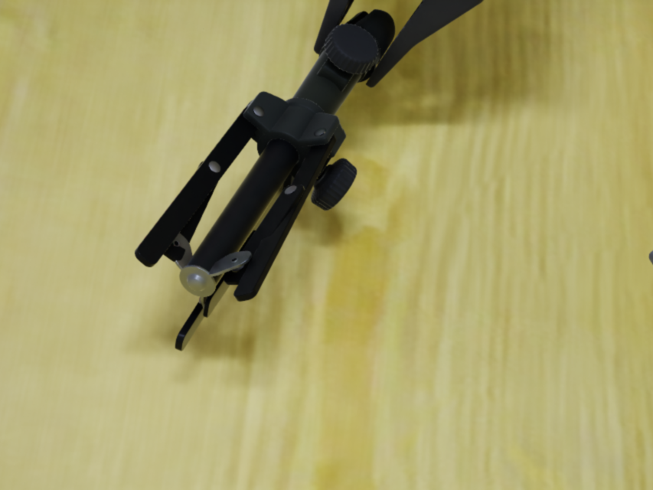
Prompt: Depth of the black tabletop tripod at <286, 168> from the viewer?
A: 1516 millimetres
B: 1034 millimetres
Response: B: 1034 millimetres

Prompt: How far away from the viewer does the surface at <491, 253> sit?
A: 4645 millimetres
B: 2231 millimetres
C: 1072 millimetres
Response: C: 1072 millimetres

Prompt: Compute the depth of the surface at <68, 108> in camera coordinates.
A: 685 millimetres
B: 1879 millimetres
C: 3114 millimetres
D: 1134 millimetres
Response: D: 1134 millimetres

